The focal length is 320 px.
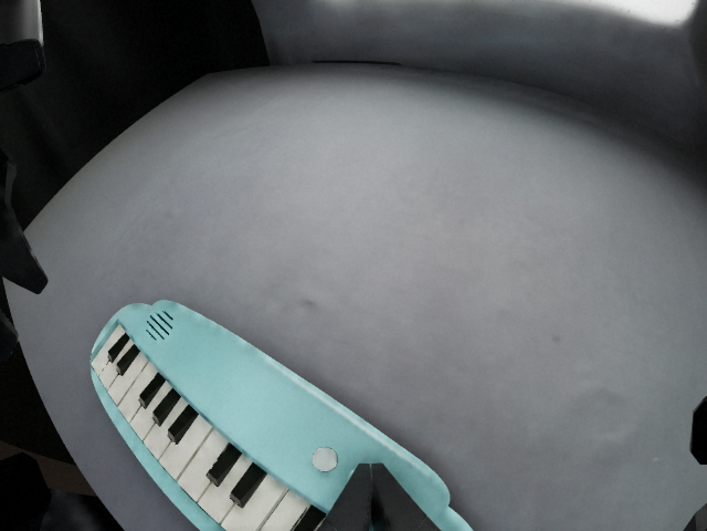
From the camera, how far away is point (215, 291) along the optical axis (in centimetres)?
19.9

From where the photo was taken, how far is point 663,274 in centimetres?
15.5

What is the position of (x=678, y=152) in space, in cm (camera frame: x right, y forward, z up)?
(43.1, 24.1, 15.0)

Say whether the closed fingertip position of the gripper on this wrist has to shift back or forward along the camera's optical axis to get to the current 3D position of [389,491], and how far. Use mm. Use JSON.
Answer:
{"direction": "back", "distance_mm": 21}

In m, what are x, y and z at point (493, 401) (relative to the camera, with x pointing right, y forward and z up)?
(0.069, 0.136, -0.066)

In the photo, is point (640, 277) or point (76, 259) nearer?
point (640, 277)

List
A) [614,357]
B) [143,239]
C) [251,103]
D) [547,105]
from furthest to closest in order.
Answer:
[251,103] → [547,105] → [143,239] → [614,357]

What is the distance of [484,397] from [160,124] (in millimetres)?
573

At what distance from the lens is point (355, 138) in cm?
29.0

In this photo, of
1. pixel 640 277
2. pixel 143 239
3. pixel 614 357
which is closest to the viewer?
pixel 614 357

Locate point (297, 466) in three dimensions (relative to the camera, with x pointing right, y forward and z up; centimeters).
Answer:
(-2.2, 10.7, -8.0)

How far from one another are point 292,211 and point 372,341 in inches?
4.78

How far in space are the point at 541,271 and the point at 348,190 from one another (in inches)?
5.99

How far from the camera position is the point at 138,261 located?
0.230m

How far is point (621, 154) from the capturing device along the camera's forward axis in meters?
0.241

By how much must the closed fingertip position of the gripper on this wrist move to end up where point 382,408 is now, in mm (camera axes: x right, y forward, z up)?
(9, 46, 5)

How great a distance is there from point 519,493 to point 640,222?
0.748ft

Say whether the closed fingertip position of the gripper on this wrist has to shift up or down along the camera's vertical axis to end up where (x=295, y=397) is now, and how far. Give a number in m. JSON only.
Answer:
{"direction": "up", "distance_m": 0.018}

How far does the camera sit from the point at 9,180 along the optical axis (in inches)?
3.88

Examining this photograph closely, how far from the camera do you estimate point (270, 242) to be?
21.9 centimetres

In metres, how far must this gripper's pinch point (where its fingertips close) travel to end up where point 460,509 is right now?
0.055

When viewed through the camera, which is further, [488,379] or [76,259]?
[76,259]

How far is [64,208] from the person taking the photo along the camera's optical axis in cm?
33.3

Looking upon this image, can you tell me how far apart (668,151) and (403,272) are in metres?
0.407

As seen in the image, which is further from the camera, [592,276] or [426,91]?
[426,91]

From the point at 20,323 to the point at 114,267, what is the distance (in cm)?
16.7

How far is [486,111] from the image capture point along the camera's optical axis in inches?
11.95
